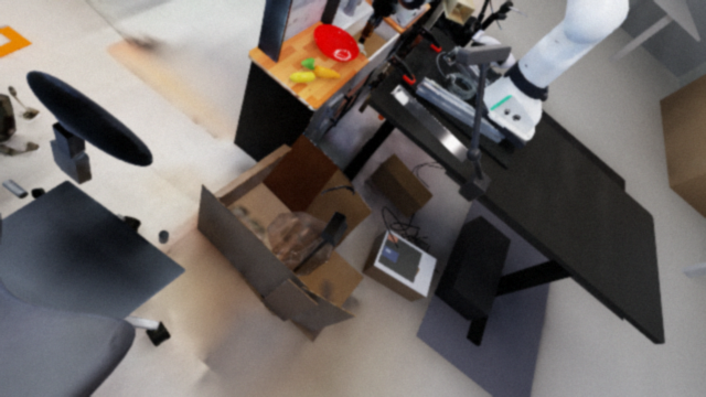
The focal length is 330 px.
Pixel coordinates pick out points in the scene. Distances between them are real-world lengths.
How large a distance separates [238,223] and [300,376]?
64.8 centimetres

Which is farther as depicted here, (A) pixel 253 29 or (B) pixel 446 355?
(A) pixel 253 29

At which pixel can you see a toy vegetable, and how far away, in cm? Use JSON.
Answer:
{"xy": [319, 71], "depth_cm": 112.0}

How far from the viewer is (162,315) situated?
1.152 metres

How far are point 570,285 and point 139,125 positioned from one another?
2511 millimetres

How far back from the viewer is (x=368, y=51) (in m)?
1.488

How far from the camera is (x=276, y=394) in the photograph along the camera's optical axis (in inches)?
46.76

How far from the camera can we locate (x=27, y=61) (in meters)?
1.338

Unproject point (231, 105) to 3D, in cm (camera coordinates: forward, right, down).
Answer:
(164.0, -60.1, -45.9)

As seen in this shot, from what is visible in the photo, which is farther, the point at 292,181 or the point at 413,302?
the point at 413,302

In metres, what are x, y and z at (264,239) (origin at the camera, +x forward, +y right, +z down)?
(1.407, -0.375, 0.175)

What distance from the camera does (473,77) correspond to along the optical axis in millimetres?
1187

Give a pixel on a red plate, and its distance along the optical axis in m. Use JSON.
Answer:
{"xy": [328, 34], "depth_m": 1.274}

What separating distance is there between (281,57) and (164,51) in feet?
2.873

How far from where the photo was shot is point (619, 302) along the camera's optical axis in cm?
103.5

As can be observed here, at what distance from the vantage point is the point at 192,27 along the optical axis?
69.06 inches

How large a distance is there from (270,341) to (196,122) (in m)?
1.009

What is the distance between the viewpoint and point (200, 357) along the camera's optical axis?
1.143m

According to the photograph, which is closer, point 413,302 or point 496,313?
point 413,302
